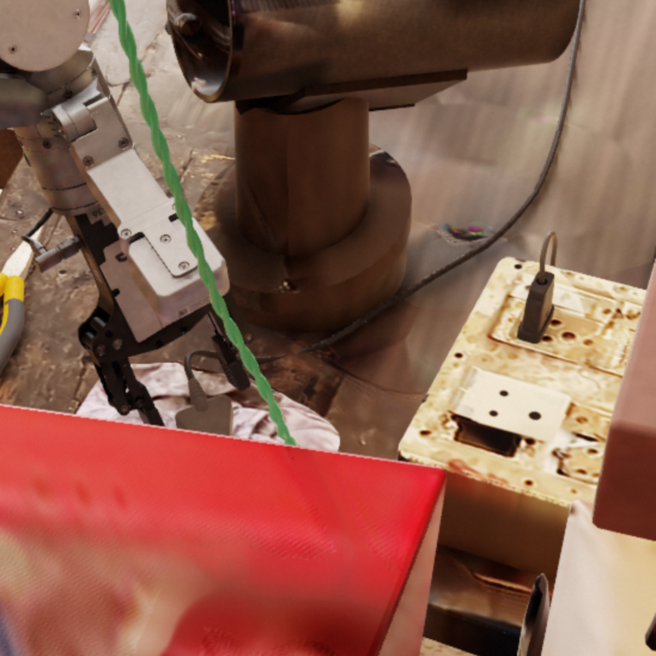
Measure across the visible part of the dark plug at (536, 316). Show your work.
Actual size ≈ 4.3 cm
Endpoints: (530, 342), (549, 271)
Size in the image = sqrt((549 - 530)^2 + (342 - 271)^2) = 73 px
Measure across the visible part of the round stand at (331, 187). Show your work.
Actual size ≈ 12.2 cm
Endpoints: (234, 157), (411, 212)
Size in the image = sqrt((411 - 234)^2 + (212 - 157)^2) = 185 px
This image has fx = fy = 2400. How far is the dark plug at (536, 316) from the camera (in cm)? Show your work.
Distance = focal length * actual size / size in the image = 2400 * 4.3 / 73 = 141.4 cm
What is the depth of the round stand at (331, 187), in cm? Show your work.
Distance = focal length * actual size / size in the image = 2400 * 12.2 / 185 = 158.3 cm
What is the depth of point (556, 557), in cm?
135.1
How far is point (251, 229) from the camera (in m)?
1.527
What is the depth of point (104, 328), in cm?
135.4
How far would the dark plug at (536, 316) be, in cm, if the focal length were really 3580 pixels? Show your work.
Distance = focal length * actual size / size in the image = 3580 * 4.3 / 73 = 210.9 cm
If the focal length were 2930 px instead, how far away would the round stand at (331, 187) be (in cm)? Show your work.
Distance = focal length * actual size / size in the image = 2930 * 12.2 / 185 = 193.2 cm
